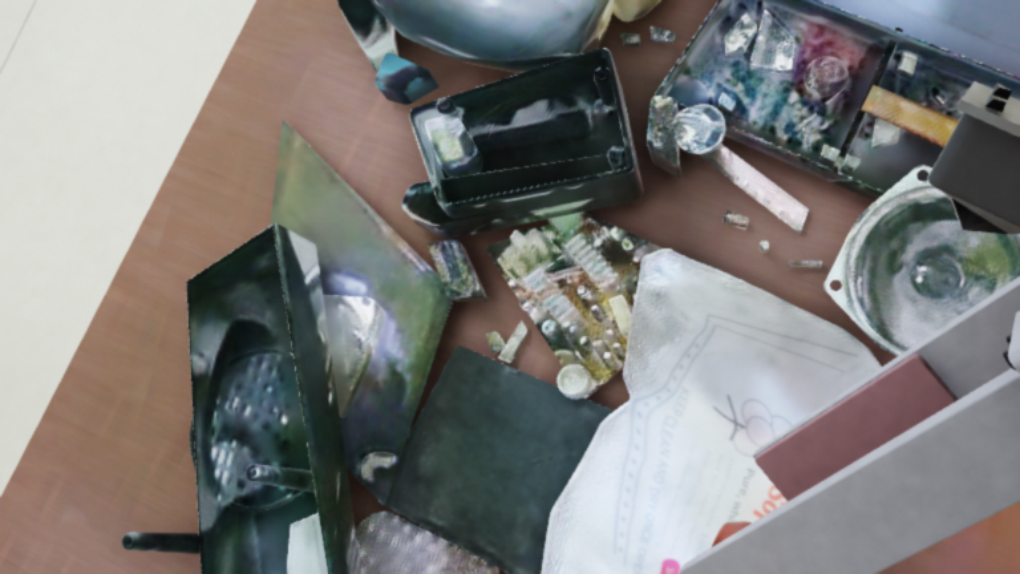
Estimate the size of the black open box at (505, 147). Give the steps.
Actual size ≈ 10.6 cm
Endpoints: (425, 165), (629, 122)
Size in pixels = sqrt((629 - 425)^2 + (165 - 122)^2) = 208 px
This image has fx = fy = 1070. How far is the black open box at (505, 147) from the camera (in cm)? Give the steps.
Distance = focal length * actual size / size in pixels = 1070 * 10.6 / 208 = 54.5 cm
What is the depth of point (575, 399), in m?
0.53
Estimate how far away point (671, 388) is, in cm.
49.6
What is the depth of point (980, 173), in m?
0.21
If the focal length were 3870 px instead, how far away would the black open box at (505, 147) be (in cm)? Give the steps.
Distance = focal length * actual size / size in pixels = 3870 * 10.6 / 208 = 197.2 cm
